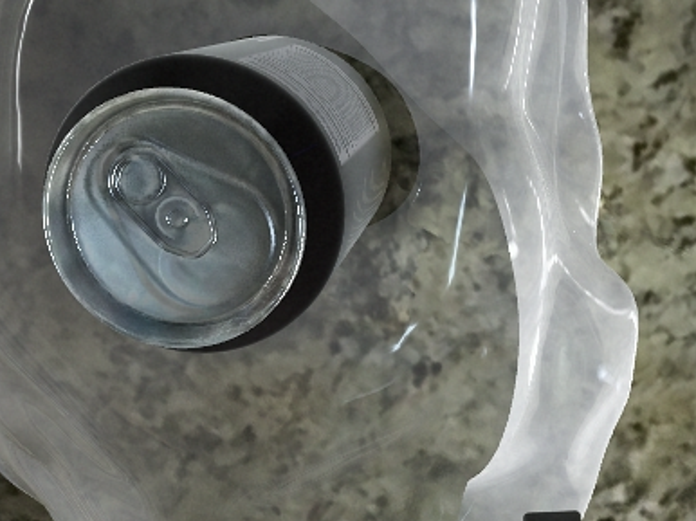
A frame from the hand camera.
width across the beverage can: 64mm
